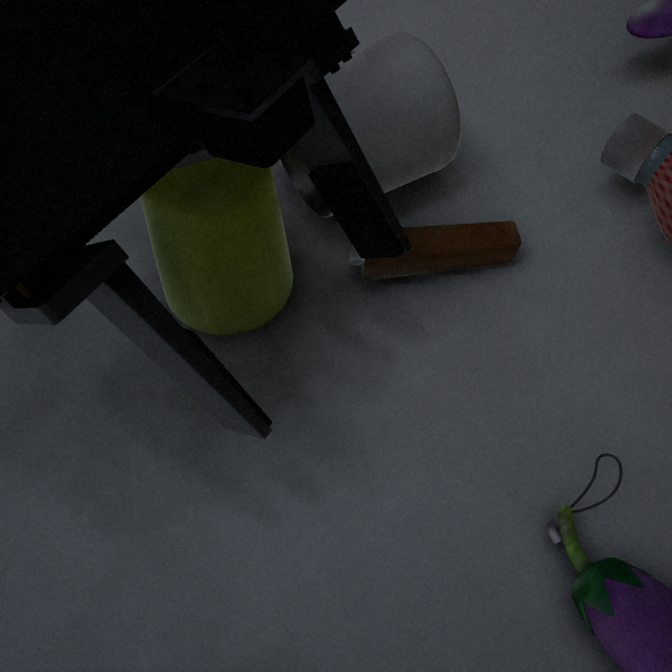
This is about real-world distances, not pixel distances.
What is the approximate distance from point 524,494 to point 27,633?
21.0 centimetres

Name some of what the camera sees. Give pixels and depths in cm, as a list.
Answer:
- purple plush eggplant keychain [607, 602]: 23.2 cm

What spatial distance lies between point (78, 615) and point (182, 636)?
0.043 metres

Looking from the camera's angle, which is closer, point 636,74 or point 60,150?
point 60,150

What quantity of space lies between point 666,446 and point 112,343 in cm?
26.9

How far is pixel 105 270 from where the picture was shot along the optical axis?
0.168 m

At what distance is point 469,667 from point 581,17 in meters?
0.451

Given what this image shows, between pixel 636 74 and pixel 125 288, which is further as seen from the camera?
pixel 636 74

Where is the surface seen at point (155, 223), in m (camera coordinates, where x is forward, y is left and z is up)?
(0.269, 0.076, 0.048)

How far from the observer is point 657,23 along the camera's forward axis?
1.294 ft

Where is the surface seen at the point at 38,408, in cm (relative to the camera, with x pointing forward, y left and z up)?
(30.1, 14.1, -3.5)

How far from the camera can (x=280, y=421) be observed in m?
0.297

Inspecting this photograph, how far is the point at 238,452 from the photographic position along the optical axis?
0.289 metres

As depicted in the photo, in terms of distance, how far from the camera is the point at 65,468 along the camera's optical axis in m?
0.285

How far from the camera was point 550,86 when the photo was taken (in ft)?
1.408

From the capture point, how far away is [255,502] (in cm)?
27.6

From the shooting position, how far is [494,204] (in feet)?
1.217

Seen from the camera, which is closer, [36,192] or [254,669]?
[36,192]
